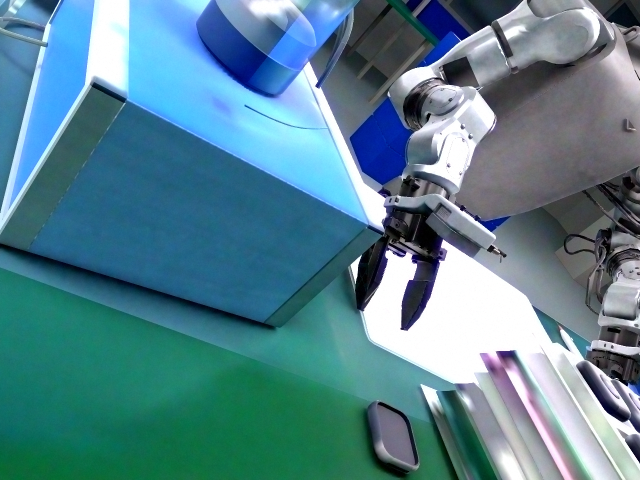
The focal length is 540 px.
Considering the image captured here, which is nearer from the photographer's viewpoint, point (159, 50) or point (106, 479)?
point (106, 479)

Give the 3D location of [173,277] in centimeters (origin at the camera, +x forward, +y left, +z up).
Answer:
(33.7, 9.1, -2.4)

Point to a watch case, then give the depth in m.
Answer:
(387,445), 0.386 m

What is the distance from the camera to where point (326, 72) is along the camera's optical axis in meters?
0.403

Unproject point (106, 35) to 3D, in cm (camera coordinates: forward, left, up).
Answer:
(27.0, 10.7, 10.2)

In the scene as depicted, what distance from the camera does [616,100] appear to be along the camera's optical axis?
664 mm

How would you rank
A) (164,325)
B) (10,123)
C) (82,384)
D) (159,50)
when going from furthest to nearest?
1. (10,123)
2. (164,325)
3. (159,50)
4. (82,384)

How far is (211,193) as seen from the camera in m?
0.296

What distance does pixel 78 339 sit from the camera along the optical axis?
28.2cm

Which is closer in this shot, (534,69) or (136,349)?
(136,349)

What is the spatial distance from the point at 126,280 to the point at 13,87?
17.4 cm

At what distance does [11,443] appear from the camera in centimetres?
22.7

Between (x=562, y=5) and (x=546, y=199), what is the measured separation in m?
0.288

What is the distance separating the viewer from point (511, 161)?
2.439 feet

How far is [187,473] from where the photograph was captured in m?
0.274

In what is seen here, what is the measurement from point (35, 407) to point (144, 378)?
6.1 cm

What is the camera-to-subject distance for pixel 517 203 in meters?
0.814

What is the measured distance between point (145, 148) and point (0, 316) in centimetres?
10.7
